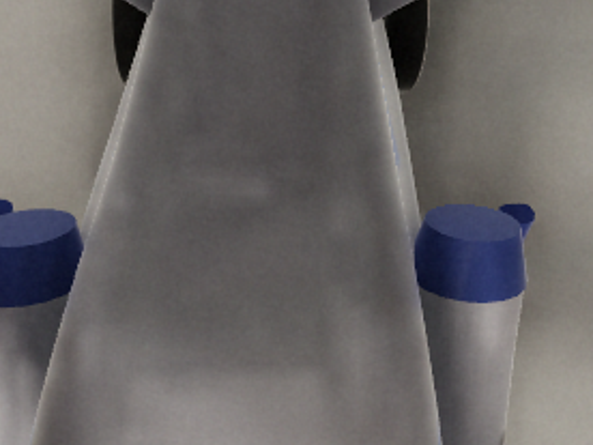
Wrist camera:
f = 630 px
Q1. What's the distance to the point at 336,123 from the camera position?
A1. 6.3 centimeters.

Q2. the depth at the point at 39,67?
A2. 12.3 centimeters.

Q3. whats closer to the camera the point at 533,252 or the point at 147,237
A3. The point at 147,237.

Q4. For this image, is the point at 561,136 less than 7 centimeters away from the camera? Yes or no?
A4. No.

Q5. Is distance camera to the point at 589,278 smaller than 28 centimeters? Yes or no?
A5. Yes.

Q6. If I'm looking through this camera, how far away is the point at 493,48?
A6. 12.6 centimeters.

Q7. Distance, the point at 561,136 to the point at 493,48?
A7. 2.5 centimeters.

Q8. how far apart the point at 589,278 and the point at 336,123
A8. 10.7 centimeters.

